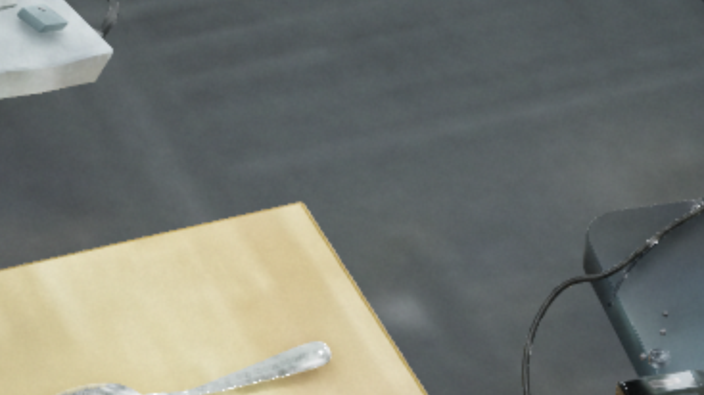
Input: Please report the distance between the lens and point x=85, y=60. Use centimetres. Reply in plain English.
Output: 108.4 centimetres or so.
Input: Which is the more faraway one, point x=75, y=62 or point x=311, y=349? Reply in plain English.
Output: point x=311, y=349
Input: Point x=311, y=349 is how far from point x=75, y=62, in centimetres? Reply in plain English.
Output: Just about 24.3 centimetres.
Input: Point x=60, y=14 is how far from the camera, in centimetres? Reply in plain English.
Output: About 109.7 centimetres from the camera.
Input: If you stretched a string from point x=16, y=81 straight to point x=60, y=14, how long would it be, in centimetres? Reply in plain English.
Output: It comes to 5.9 centimetres.
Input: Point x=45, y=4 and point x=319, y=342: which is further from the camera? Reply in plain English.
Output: Point x=319, y=342 is further.
